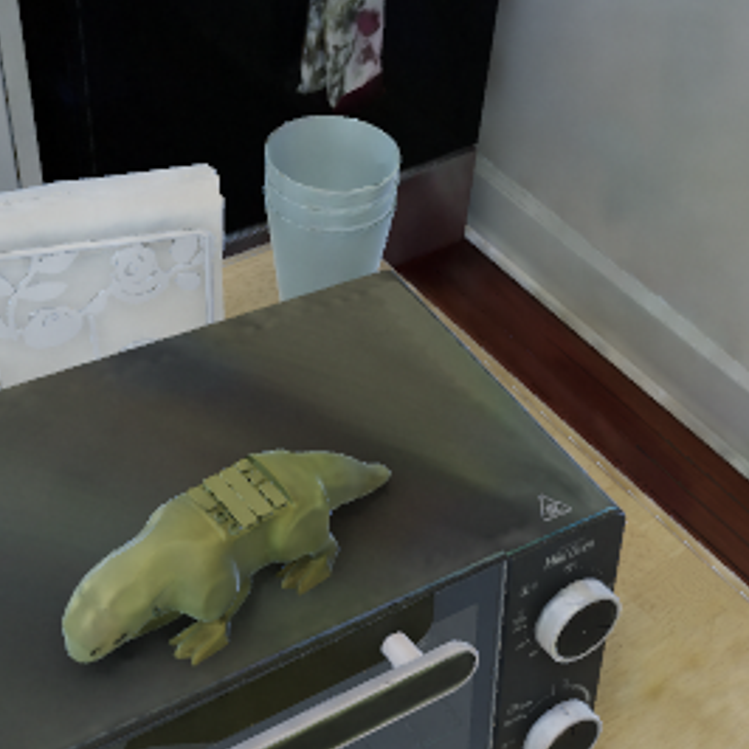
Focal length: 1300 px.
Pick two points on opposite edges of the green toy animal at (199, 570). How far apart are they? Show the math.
Real size ~ 14.8 cm
Endpoints: (72, 656), (363, 461)
Apparent size = sqrt((363 - 72)**2 + (656 - 461)**2) = 350 px
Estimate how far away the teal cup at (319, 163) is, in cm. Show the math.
Real size ~ 9.0 cm
Endpoints: (267, 163), (399, 163)
Apparent size = 399 - 267 = 132 px
Depth = focal length * real size / apparent size = 1300 * 9.0 / 132 = 88.6 cm
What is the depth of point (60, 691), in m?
0.511
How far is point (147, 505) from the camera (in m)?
0.580
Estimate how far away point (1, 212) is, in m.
0.760
